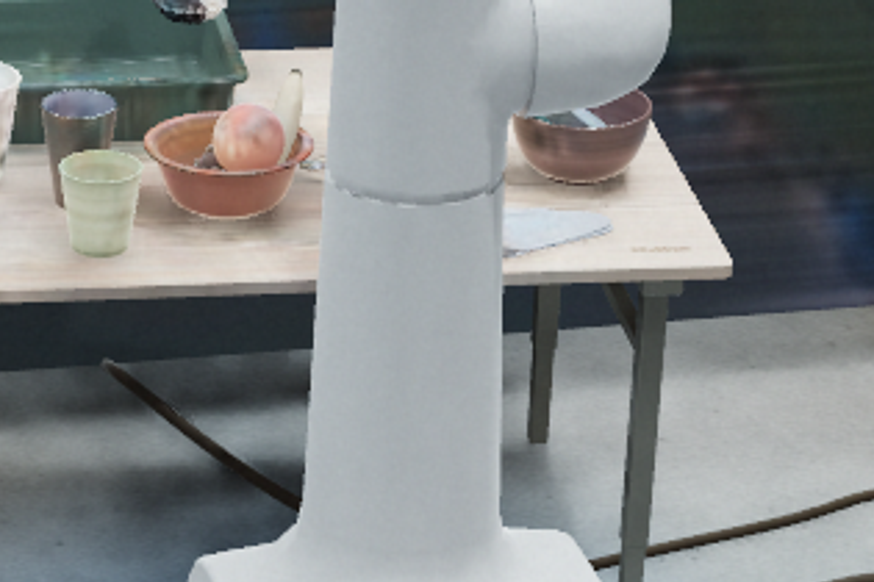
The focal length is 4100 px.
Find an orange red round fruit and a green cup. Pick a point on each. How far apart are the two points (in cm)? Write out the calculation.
Orange red round fruit: at (237, 148), depth ~ 396.9 cm
Green cup: at (84, 184), depth ~ 390.8 cm
Offset across the image ~ 15.4 cm
Depth offset = 396.9 - 390.8 = 6.1 cm
Total distance = sqrt(offset across the image**2 + depth offset**2) = sqrt(15.4**2 + 6.1**2) = 16.6 cm
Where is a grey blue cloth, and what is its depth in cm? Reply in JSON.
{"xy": [550, 228], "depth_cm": 399.5}
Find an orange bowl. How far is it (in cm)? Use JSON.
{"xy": [173, 156], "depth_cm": 408.1}
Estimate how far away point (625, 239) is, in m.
3.995
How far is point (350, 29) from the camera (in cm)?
345.0
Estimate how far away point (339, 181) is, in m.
3.518
